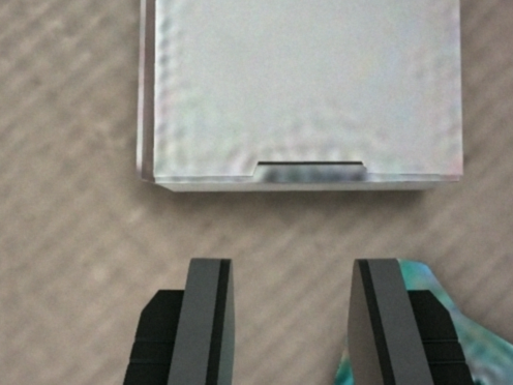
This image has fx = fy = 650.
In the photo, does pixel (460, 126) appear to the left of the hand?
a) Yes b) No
b
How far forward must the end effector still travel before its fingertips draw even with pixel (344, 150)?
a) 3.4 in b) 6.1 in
a
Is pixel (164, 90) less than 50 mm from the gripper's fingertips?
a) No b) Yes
a
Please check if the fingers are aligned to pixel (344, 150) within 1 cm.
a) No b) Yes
a
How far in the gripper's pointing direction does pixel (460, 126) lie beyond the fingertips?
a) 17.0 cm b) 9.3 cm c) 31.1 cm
b
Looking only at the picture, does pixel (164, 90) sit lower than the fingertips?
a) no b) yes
a
